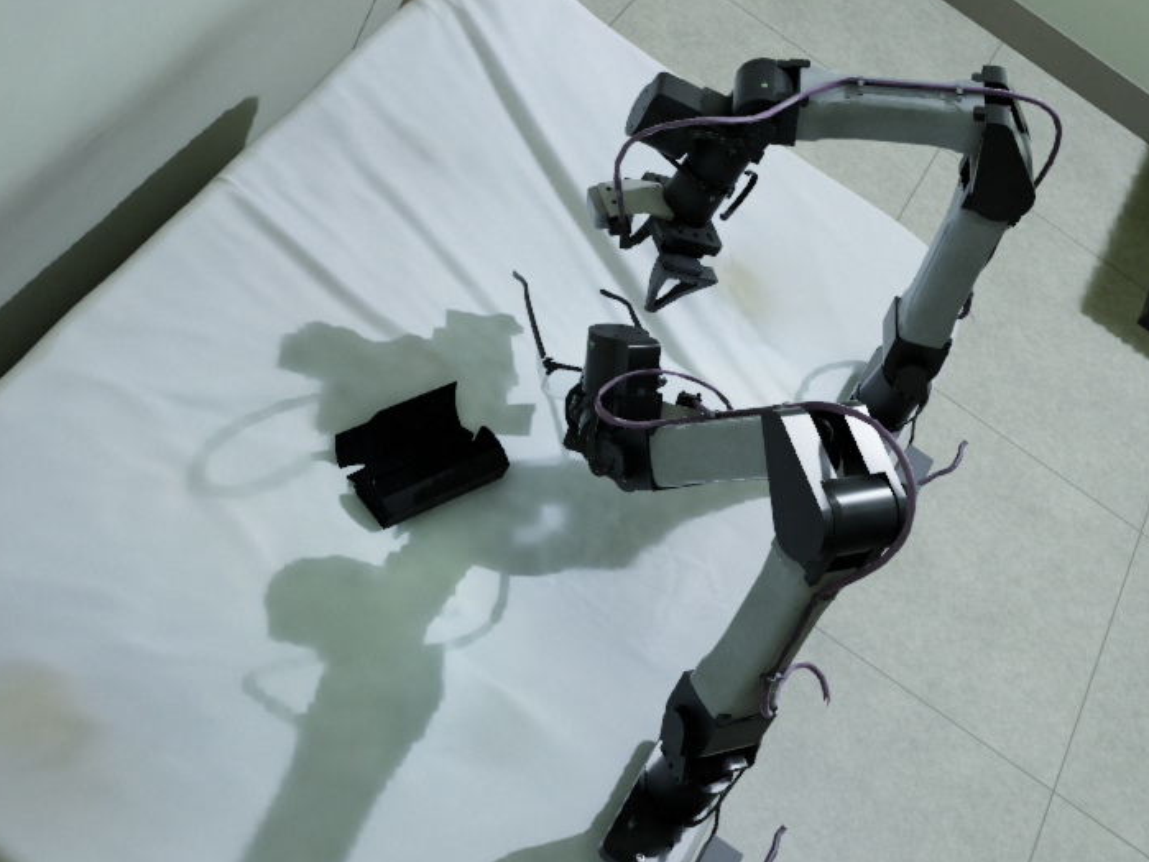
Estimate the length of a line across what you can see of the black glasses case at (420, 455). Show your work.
Real size ~ 10.9 cm
Opposite edges: (397, 404), (442, 504)
Size in pixels = sqrt((442 - 397)**2 + (504 - 404)**2) = 110 px
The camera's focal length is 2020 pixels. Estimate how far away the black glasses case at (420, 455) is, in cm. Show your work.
Depth = focal length * real size / size in pixels = 2020 * 10.9 / 110 = 200.2 cm
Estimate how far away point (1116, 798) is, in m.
2.888
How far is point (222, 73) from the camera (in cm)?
240.1
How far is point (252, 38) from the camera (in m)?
2.423
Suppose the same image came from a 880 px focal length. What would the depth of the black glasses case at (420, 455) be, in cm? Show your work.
Depth = focal length * real size / size in pixels = 880 * 10.9 / 110 = 87.2 cm
